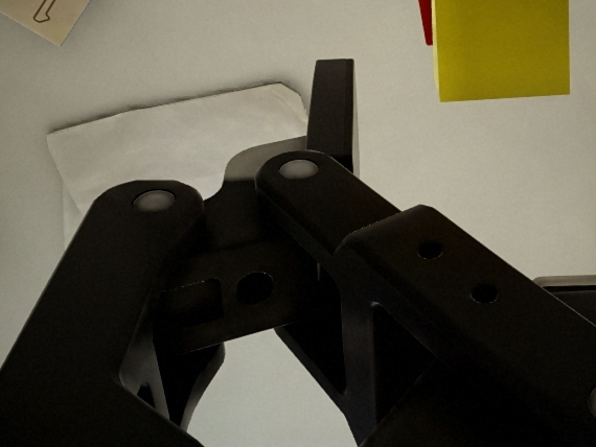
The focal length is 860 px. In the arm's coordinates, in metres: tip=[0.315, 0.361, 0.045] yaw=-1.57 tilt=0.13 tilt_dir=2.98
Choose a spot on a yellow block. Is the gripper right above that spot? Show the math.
Yellow block: at (474, 4)
Going straight down, the gripper lands at: (518, 30)
Gap right in the image ≈ -0.009 m
Gap up in the image ≈ 0.005 m
Image right, in the arm's axes = (cos(yaw), sin(yaw)) = (cos(-1.57), sin(-1.57)) = (0.001, -1.000)
Image up, in the arm's axes = (-sin(yaw), cos(yaw)) = (1.000, 0.001)
Move = gap right × image right + gap up × image up = -0.009 × (0.001, -1.000) + 0.005 × (1.000, 0.001) = (0.005, 0.009) m
Target = tip + move = (0.315, 0.361) + (0.005, 0.009) = (0.320, 0.370) m
Distance to move = √(0.005² + 0.009²) = 0.010 m
Lined up (within 0.02 m)? 0.010 < 0.02, so yes
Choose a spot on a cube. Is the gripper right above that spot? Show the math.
Cube: at (43, 4)
Going straight down, the gripper lands at: (518, 30)
Gap right in the image ≈ -0.160 m
Gap up in the image ≈ -0.058 m (measured parallel to the ground, though from here the point appears above the landing spot)
Image right, in the arm's axes = (cos(yaw), sin(yaw)) = (cos(-1.57), sin(-1.57)) = (0.001, -1.000)
Image up, in the arm's axes = (-sin(yaw), cos(yaw)) = (1.000, 0.001)
Move = gap right × image right + gap up × image up = -0.160 × (0.001, -1.000) + (-0.058) × (1.000, 0.001) = (-0.058, 0.160) m
Target = tip + move = (0.315, 0.361) + (-0.058, 0.160) = (0.257, 0.521) m
Distance to move = √((-0.058)² + 0.160²) = 0.170 m
Lined up (within 0.02 m)? 0.170 ≥ 0.02, so no
